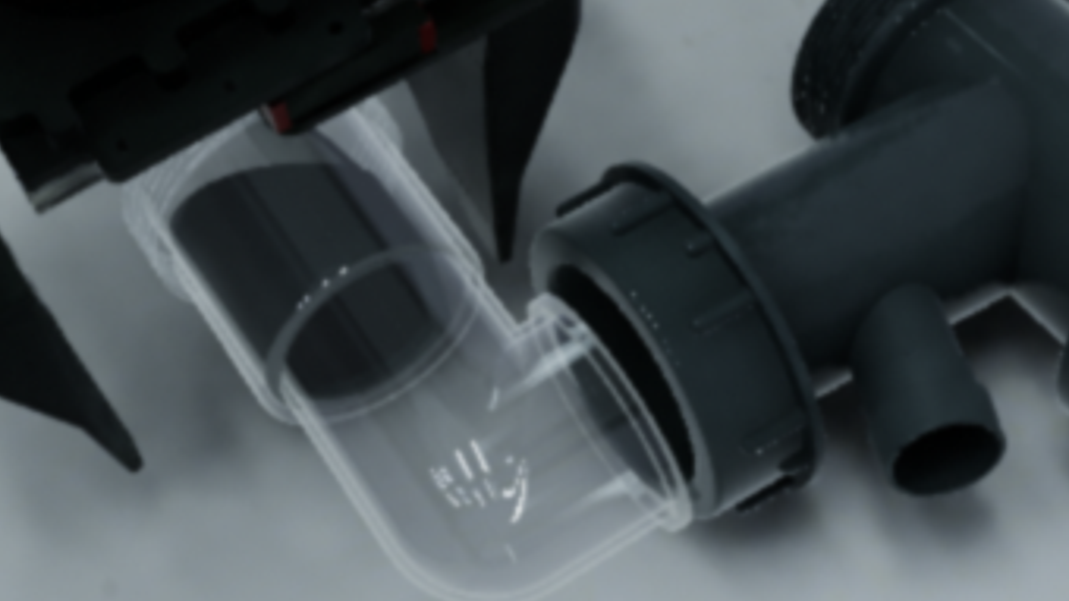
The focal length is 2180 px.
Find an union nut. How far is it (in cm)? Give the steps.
Position in the image: (652, 272)
Endpoints: (583, 191), (793, 490)
Apparent size = √((793 - 583)² + (490 - 191)²) = 365 px
True size ≈ 6.7 cm
Distance from the camera = focal length × true size / apparent size = 2180 × 6.7 / 365 = 40.0 cm
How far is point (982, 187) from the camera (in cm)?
39.9
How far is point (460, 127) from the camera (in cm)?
41.1
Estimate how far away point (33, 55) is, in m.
0.36
